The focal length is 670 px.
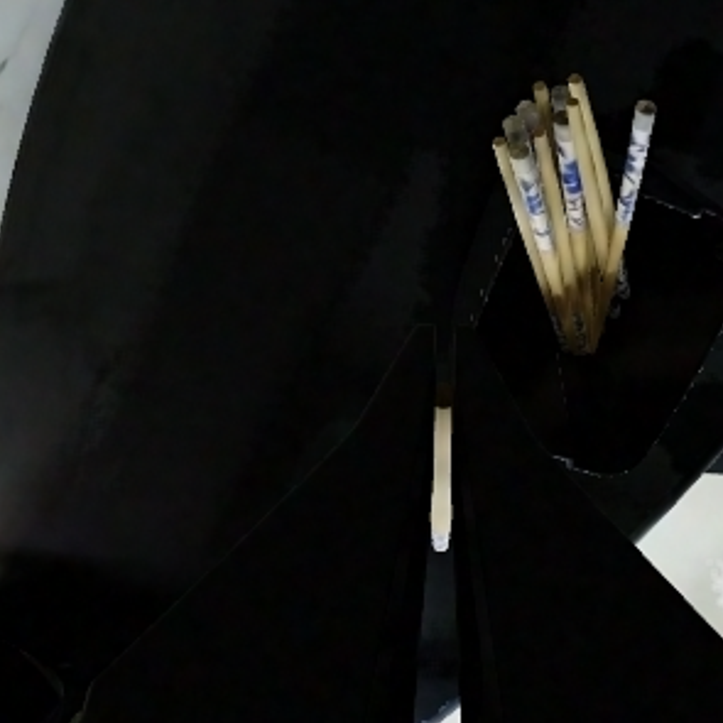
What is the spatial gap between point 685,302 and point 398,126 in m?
0.190

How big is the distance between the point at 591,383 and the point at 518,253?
9.2 centimetres

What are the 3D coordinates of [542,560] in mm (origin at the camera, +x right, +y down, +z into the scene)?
(14, 17, 52)

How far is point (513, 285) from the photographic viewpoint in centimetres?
40.7

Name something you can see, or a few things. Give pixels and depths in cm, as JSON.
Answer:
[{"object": "wooden chopstick", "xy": [635, 172], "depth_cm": 23.4}]

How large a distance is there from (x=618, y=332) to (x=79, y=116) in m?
0.376

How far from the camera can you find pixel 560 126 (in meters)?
0.208

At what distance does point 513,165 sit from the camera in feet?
0.706

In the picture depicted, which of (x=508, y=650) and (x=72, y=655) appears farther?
(x=72, y=655)

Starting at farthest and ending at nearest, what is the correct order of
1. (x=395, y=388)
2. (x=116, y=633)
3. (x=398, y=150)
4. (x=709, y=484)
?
(x=709, y=484), (x=116, y=633), (x=398, y=150), (x=395, y=388)

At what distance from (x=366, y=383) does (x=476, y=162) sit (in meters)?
0.169

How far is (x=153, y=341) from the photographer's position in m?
0.475

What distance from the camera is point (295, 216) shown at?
411mm

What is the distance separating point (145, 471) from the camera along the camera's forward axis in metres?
0.542

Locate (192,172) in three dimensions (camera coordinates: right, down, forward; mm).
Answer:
(-109, -116, 407)

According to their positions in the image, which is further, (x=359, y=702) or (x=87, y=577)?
(x=87, y=577)

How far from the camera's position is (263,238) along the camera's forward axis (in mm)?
422

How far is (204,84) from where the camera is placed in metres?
0.377
